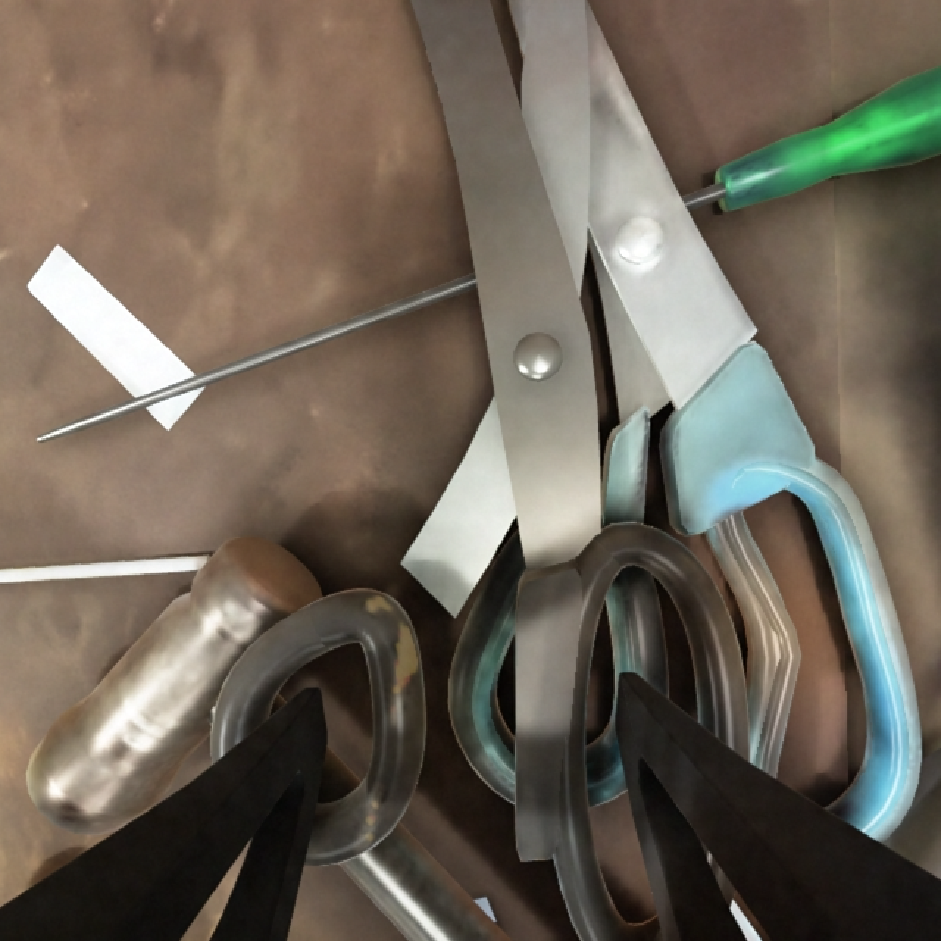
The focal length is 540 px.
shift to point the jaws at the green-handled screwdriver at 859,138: Right by 8.0 centimeters, then up by 10.6 centimeters
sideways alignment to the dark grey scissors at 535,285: Right by 1.4 centimeters
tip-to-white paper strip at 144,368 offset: Left by 9.0 centimeters, then up by 5.6 centimeters, then forward by 6.5 centimeters
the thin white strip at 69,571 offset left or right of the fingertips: Left by 11.0 centimeters
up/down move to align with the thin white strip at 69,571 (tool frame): Up by 0.4 centimeters
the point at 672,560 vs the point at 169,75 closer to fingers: The point at 672,560
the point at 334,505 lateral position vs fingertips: Left by 3.5 centimeters
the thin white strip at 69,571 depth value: 14.7 centimeters
